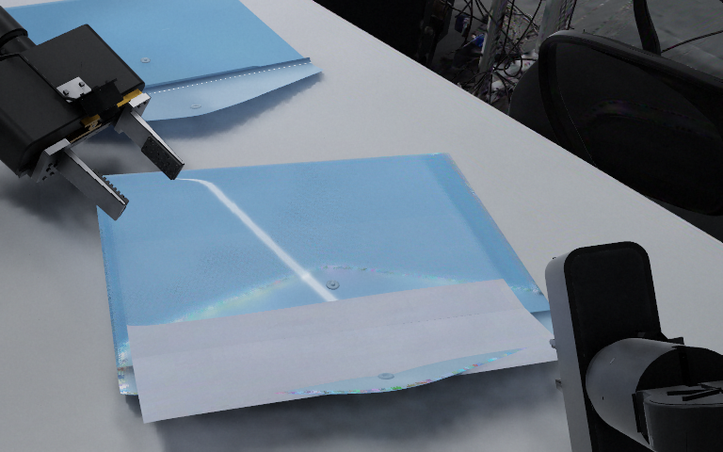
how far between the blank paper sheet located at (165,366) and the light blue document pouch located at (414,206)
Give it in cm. 29.1 cm
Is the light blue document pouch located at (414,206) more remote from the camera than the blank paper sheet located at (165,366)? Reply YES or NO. YES
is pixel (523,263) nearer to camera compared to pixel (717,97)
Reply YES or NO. YES
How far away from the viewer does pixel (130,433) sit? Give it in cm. 56.2 cm
